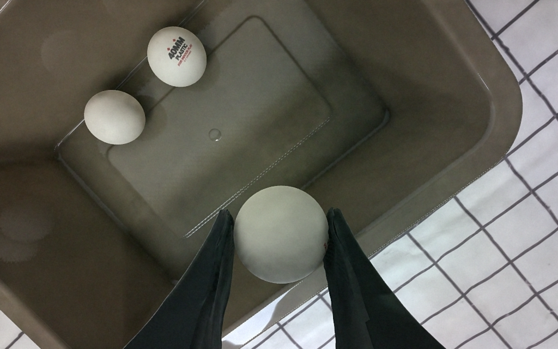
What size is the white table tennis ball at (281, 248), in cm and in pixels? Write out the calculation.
True size ≈ 3.7 cm
Edges: (281, 186), (281, 283)
Apparent size = 283 - 186 = 97 px
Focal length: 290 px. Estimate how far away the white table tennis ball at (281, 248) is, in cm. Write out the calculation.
Distance = focal length * true size / apparent size = 290 * 3.7 / 97 = 11.1 cm
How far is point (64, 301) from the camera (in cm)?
19.5
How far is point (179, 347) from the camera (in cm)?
7.4
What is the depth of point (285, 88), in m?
0.230
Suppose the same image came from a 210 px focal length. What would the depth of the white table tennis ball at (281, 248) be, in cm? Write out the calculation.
Distance = focal length * true size / apparent size = 210 * 3.7 / 97 = 8.0 cm
